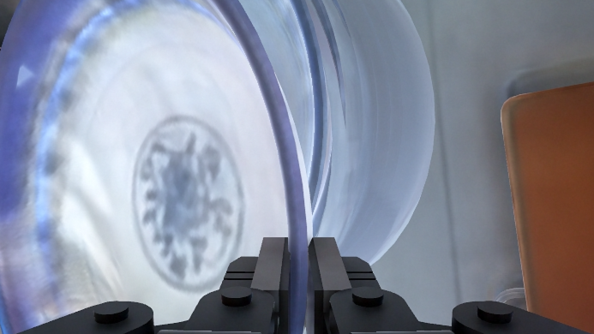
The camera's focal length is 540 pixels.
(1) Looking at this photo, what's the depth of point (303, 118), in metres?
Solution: It's 0.220 m away.
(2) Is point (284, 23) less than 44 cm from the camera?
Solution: Yes.
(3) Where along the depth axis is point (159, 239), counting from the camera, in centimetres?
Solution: About 20.7 cm from the camera.
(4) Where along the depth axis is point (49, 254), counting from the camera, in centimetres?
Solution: Estimated at 22.8 cm.
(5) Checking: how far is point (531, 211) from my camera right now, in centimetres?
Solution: The depth is 22.8 cm.
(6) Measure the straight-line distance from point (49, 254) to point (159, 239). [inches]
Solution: approx 2.3 in
